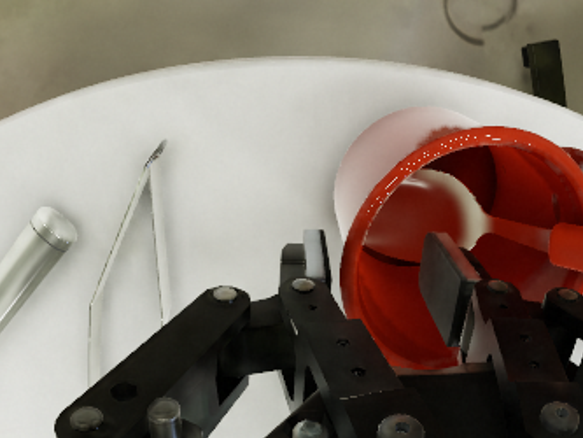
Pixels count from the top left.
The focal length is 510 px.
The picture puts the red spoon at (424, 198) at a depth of 21.4 cm.
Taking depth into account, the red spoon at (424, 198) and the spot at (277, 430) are 15.3 cm apart.
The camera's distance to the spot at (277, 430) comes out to 7.9 cm.
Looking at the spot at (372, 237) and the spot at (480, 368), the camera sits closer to the spot at (480, 368).
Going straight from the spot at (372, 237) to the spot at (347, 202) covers 4.6 cm.
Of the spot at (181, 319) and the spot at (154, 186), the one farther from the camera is the spot at (154, 186).
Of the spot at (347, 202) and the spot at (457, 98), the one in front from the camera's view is the spot at (347, 202).
